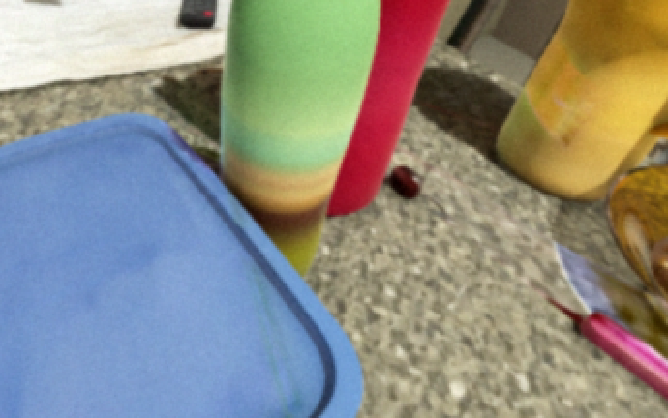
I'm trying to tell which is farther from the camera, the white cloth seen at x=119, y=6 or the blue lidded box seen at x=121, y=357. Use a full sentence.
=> Between the white cloth seen at x=119, y=6 and the blue lidded box seen at x=121, y=357, the object deeper in the scene is the white cloth.
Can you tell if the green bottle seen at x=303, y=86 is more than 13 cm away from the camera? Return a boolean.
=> True
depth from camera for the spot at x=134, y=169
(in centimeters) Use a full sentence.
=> Seen from the camera, the spot at x=134, y=169 lies at a depth of 24.8 cm.
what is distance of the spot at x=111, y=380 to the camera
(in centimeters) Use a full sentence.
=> The camera's distance to the spot at x=111, y=380 comes out to 17.5 cm.
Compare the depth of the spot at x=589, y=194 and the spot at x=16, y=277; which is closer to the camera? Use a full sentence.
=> When the spot at x=589, y=194 and the spot at x=16, y=277 are compared by distance to the camera, the closer is the spot at x=16, y=277.
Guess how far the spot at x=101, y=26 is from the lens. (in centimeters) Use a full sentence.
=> The camera's distance to the spot at x=101, y=26 comes out to 48.2 cm.
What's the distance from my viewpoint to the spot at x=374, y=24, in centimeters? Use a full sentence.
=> The spot at x=374, y=24 sits 19.6 cm from the camera.
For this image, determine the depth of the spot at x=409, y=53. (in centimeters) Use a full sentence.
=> The distance from the camera to the spot at x=409, y=53 is 27.4 cm.
